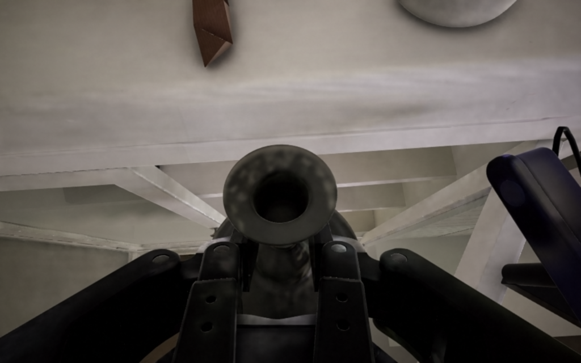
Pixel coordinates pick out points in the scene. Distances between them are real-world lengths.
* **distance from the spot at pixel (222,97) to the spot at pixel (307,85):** 2.3 inches
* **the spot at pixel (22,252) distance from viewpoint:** 31.2 inches
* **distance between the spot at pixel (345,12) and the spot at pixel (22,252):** 38.7 inches
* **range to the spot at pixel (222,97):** 8.1 inches
